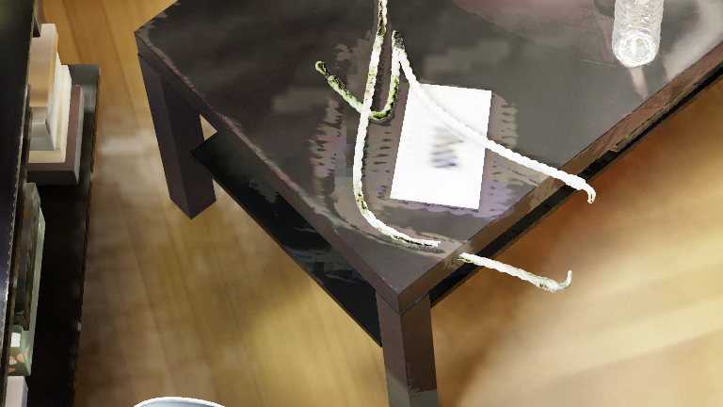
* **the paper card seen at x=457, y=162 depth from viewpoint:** 3.42 m
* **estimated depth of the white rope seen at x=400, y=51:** 3.51 m
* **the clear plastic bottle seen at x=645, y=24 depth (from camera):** 3.40 m
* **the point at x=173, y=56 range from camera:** 3.53 m
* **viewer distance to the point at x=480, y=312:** 3.80 m
